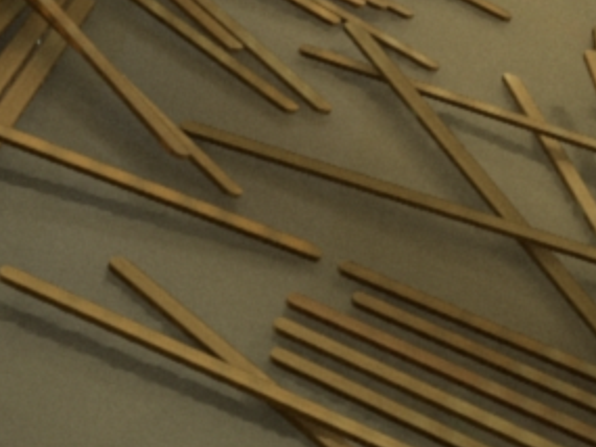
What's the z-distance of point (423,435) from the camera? 0.417 meters
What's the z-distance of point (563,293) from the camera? 0.482 meters
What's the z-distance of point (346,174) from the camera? 0.493 meters
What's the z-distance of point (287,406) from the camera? 0.403 meters
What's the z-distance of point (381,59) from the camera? 0.548 meters
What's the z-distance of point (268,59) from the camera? 0.537 meters
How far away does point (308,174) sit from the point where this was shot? 0.491 meters
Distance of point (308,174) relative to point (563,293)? 0.059 meters
